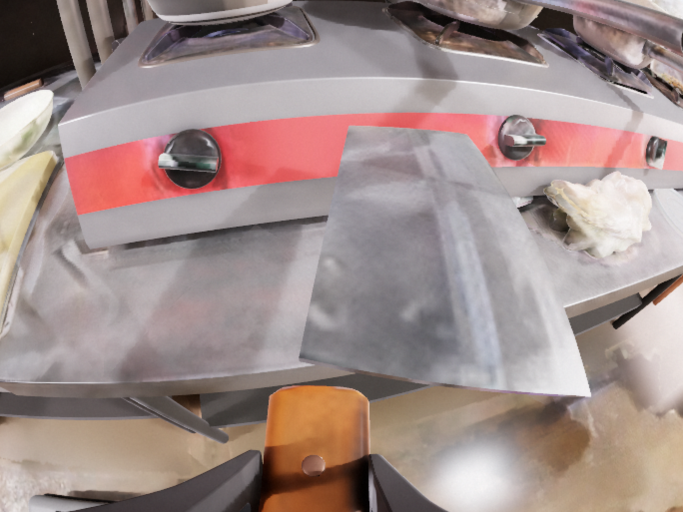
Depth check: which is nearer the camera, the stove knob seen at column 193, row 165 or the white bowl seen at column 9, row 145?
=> the stove knob
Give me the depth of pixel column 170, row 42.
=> 28.1 centimetres
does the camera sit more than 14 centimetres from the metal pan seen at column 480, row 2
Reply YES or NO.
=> YES
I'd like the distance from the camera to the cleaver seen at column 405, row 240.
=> 14.3 centimetres
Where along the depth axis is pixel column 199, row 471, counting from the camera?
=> 83.0 centimetres
